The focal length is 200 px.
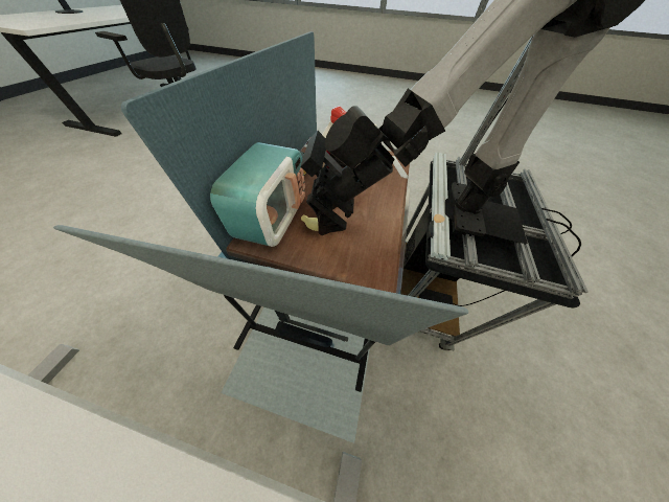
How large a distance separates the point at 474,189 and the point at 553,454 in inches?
42.91

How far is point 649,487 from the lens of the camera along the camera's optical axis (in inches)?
28.64

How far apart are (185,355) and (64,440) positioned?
2.689 ft

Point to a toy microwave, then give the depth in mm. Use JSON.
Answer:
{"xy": [269, 176], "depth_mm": 384}

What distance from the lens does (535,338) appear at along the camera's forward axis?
102.1 cm

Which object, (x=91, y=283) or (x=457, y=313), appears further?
(x=91, y=283)

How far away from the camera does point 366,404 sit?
0.836m

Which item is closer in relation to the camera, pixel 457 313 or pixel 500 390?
pixel 457 313

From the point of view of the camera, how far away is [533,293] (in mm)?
467

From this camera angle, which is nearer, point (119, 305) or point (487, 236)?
point (487, 236)

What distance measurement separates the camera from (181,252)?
0.942 ft

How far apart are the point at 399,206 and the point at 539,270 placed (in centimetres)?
38.1

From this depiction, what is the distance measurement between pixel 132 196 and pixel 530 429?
267.4 cm

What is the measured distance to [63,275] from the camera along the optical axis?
1.115 meters

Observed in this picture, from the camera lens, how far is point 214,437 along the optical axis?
758 millimetres

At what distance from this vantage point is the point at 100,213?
1.393m

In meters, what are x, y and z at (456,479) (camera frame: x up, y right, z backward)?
(-0.821, 0.438, -0.720)

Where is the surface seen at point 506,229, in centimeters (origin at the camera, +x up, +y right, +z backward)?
(5.7, 45.5, -53.0)
